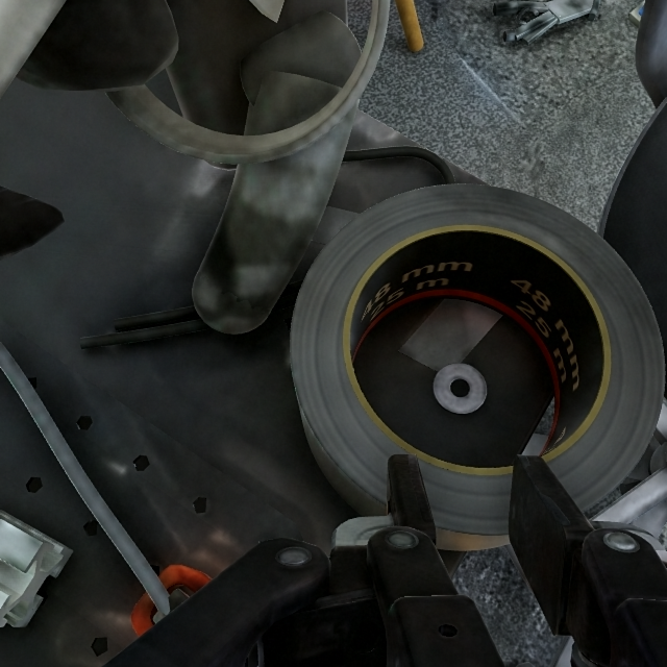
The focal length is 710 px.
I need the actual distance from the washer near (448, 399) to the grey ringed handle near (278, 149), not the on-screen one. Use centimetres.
Around 10.9cm.
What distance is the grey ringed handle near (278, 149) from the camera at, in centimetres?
Around 20.6cm.
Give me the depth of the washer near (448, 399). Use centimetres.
Around 25.5cm.
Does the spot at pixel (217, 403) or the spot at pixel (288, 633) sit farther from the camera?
The spot at pixel (217, 403).
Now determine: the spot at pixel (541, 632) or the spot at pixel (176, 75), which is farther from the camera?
The spot at pixel (541, 632).
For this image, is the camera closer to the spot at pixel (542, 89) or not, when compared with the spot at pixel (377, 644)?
No.
